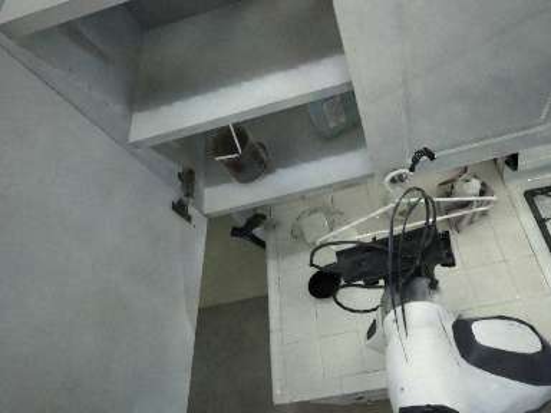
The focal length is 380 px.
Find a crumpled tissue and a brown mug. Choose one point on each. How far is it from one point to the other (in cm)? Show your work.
Crumpled tissue: pixel (465, 190), depth ≈ 99.0 cm
Brown mug: pixel (248, 157), depth ≈ 72.7 cm
Difference across the image ≈ 51.3 cm
Depth difference = 99.0 - 72.7 = 26.3 cm
Straight-line distance = sqrt(difference across the image^2 + depth difference^2) = sqrt(51.3^2 + 26.3^2) = 57.6 cm
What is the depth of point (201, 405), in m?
1.953
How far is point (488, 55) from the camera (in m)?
0.489
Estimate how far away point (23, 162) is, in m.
0.411
